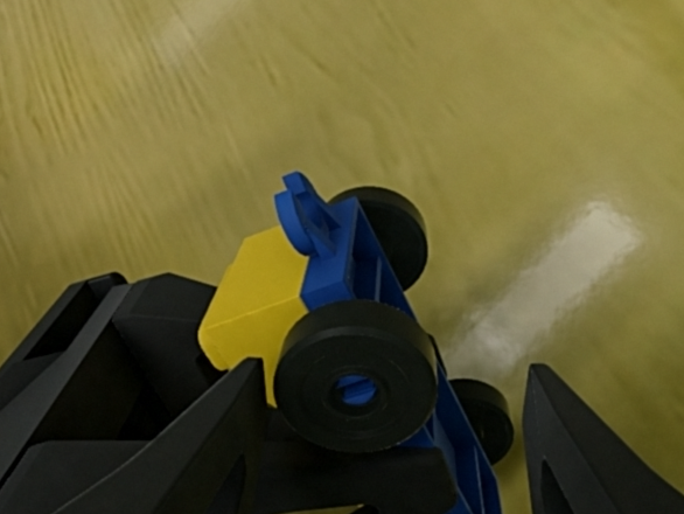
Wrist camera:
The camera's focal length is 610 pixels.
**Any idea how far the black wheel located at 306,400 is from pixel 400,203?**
roughly 1.9 inches

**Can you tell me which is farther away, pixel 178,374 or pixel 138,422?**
The farther one is pixel 138,422.

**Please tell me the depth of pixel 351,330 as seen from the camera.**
I'd estimate 4.0 inches.

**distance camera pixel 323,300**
About 4.3 inches from the camera.

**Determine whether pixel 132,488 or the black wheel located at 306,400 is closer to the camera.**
Going with pixel 132,488.

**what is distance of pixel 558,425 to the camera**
Looks like 3.5 inches.

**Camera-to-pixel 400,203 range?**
Somewhere near 5.4 inches.

